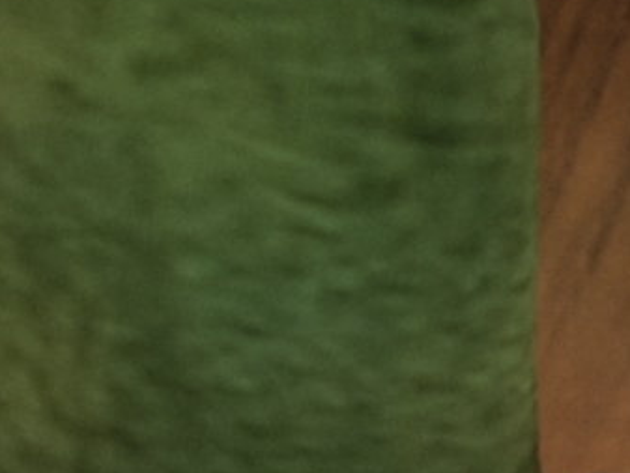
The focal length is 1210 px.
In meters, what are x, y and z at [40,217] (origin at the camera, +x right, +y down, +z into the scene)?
(-0.012, -0.001, 0.054)

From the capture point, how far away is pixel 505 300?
57 mm

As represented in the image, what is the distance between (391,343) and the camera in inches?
2.16

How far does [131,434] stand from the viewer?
2.27 inches

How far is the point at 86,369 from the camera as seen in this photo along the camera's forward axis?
5.7cm

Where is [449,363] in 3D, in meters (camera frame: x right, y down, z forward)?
(0.006, 0.006, 0.057)

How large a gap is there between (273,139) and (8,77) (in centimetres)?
1.2

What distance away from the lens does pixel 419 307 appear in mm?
55

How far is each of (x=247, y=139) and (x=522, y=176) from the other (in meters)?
0.013

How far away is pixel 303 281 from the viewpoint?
0.053 metres

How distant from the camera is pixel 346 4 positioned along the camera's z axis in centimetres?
4.8

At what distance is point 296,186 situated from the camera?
0.051m

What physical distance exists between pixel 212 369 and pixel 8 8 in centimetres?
1.8

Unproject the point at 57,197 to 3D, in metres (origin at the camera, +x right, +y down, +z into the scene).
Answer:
(-0.011, -0.002, 0.053)

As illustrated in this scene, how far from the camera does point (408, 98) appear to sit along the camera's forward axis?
50 mm
